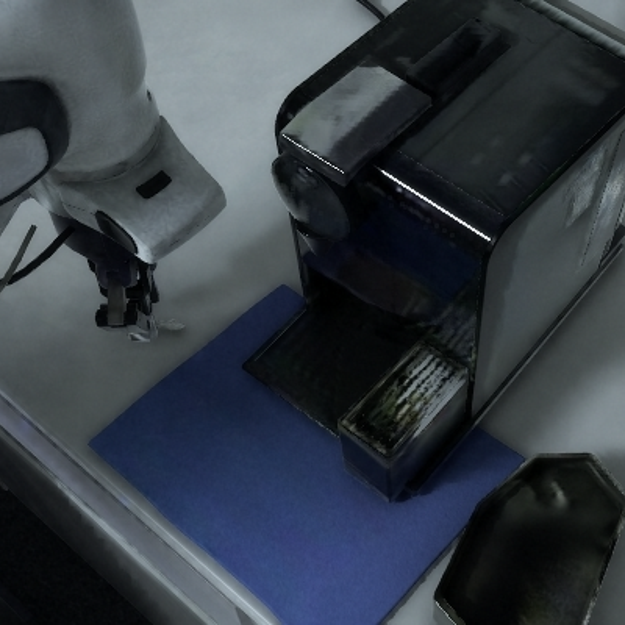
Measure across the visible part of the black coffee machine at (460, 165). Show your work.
Real size ≈ 36.5 cm
Endpoints: (273, 390), (588, 12)
Size in the image = √((588 - 273)² + (390 - 12)²) = 492 px
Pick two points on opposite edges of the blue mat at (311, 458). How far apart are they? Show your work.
Real size ≈ 24.9 cm
Endpoints: (194, 354), (431, 565)
Size in the image = √((431 - 194)² + (565 - 354)²) = 317 px
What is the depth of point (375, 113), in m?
0.607
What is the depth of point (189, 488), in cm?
73.3
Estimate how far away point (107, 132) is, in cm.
56.9
